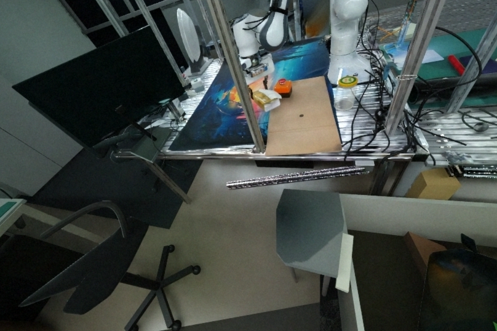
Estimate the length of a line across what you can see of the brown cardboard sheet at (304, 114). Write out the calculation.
True size ≈ 28.6 cm
Endpoints: (269, 117), (333, 113)
Size in the image = sqrt((333 - 269)^2 + (117 - 113)^2) = 64 px
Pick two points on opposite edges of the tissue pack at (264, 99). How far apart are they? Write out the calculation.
True size ≈ 11.6 cm
Endpoints: (256, 103), (277, 93)
Size in the image = sqrt((277 - 256)^2 + (103 - 93)^2) = 23 px
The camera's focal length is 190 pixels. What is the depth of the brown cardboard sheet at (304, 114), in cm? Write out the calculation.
Depth = focal length * true size / size in the image = 190 * 28.6 / 64 = 84.9 cm
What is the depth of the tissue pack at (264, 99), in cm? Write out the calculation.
Depth = focal length * true size / size in the image = 190 * 11.6 / 23 = 95.8 cm
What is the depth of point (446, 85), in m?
0.712
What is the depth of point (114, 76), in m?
0.802
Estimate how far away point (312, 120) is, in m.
0.825
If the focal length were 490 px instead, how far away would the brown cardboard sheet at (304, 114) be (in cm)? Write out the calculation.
Depth = focal length * true size / size in the image = 490 * 28.6 / 64 = 219.0 cm
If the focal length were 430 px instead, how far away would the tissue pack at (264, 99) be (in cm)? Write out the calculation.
Depth = focal length * true size / size in the image = 430 * 11.6 / 23 = 216.9 cm
